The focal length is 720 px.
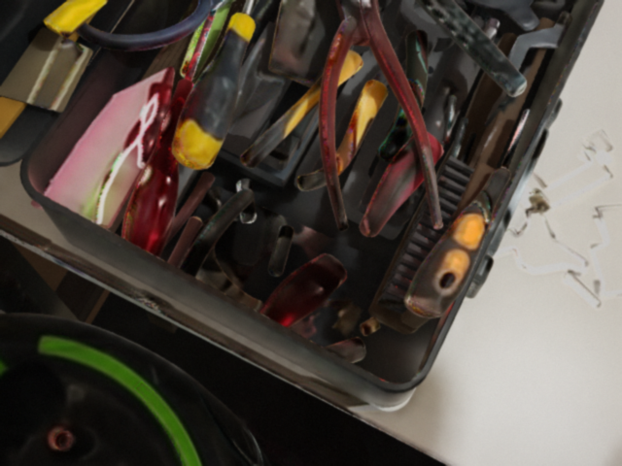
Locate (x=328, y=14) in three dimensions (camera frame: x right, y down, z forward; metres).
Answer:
(0.011, -0.139, 0.455)

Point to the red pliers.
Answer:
[355, 25]

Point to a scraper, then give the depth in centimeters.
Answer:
(41, 85), 39.8 centimeters

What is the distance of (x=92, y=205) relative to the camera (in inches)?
16.55

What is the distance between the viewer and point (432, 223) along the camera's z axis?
16.37 inches

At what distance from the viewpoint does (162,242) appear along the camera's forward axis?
0.42 metres

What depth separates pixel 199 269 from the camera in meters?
0.43

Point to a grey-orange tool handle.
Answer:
[469,236]

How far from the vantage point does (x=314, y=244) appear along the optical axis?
0.47 m

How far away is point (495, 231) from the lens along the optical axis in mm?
413

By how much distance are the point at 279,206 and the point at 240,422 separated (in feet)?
0.47

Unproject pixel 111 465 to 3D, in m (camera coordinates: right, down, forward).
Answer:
(-0.112, 0.130, 0.404)

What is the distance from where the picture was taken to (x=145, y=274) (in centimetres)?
42.8

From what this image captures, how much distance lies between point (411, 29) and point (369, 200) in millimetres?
129

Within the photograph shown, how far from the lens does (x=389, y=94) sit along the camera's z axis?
491 mm

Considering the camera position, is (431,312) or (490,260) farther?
(490,260)

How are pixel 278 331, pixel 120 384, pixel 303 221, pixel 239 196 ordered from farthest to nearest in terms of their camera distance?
pixel 303 221
pixel 239 196
pixel 120 384
pixel 278 331

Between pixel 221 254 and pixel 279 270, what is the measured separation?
4.0 cm

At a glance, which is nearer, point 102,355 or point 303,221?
point 102,355

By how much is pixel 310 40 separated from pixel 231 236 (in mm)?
133
